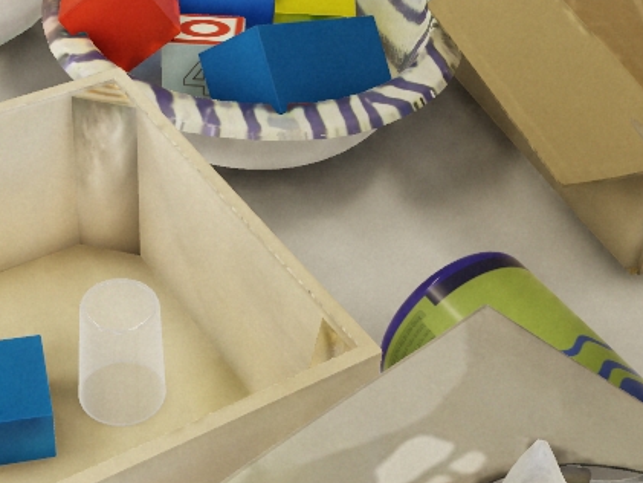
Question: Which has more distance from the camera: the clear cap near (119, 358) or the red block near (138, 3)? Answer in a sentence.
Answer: Given the red block near (138, 3) and the clear cap near (119, 358), the farther one from the lens is the red block.

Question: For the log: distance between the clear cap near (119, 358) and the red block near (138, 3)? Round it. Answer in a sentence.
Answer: A straight line from the clear cap near (119, 358) to the red block near (138, 3) would be 14 centimetres long.

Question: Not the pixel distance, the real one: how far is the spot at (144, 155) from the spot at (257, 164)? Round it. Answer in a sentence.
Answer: A string stretched from the spot at (144, 155) to the spot at (257, 164) would measure 6 centimetres.

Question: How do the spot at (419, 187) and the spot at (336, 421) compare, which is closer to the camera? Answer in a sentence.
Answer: Weighing the spot at (419, 187) against the spot at (336, 421) for camera distance, the nearer is the spot at (336, 421).

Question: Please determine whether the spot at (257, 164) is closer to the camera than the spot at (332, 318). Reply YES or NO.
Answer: NO

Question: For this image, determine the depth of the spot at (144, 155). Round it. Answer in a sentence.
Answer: The distance from the camera to the spot at (144, 155) is 37 centimetres.

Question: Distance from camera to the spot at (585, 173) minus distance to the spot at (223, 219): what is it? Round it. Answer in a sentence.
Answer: The depth of the spot at (585, 173) exceeds that of the spot at (223, 219) by 5 centimetres.

